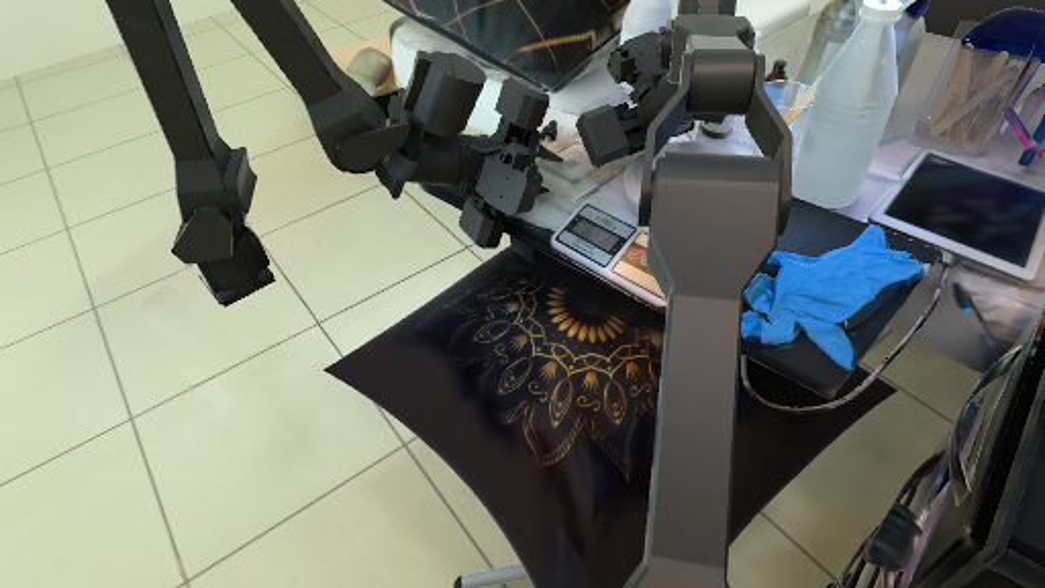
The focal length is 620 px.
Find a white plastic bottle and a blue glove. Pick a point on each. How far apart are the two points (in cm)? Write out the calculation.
White plastic bottle: pixel (858, 78), depth ~ 63.1 cm
Blue glove: pixel (872, 276), depth ~ 60.1 cm
Offset across the image ~ 20.2 cm
Depth offset = 63.1 - 60.1 = 3.0 cm
Distance = sqrt(offset across the image**2 + depth offset**2) = sqrt(20.2**2 + 3.0**2) = 20.4 cm
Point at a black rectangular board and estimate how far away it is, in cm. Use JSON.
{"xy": [811, 372], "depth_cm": 55.4}
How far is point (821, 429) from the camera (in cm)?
64.7
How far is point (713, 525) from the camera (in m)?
0.306
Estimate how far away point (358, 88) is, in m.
0.598
